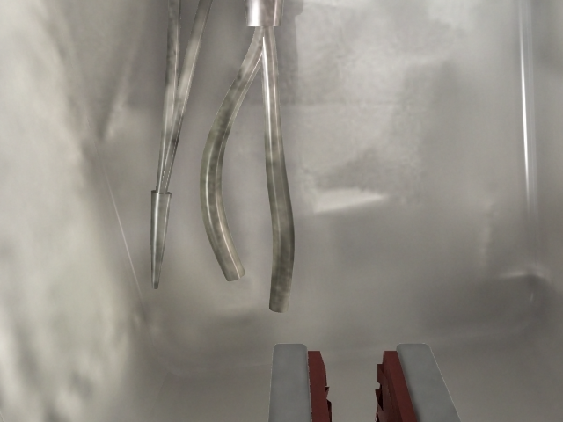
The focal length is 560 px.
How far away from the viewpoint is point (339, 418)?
0.692 ft

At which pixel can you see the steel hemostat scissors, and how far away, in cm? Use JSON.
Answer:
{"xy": [173, 100], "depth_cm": 20.5}

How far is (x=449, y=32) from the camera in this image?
200 mm

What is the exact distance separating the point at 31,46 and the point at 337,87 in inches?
4.16

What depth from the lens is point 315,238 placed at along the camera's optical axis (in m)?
0.227

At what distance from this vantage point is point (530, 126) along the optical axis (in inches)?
8.17

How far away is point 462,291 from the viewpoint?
0.233 meters

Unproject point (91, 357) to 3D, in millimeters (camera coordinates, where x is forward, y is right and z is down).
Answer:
(196, -67, 51)

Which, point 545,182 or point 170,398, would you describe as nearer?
point 545,182

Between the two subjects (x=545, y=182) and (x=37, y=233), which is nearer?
(x=37, y=233)

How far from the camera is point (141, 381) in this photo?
0.752ft

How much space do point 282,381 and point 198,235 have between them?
0.494 feet

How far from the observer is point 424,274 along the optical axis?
0.757 feet

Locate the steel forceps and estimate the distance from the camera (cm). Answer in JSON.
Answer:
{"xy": [256, 9], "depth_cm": 18.7}

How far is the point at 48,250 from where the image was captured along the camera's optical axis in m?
0.180

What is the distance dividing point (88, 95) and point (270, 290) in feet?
0.337

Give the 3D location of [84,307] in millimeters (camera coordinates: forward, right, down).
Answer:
(196, -69, 34)

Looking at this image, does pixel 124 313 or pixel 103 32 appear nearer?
pixel 103 32

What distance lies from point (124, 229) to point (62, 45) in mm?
73
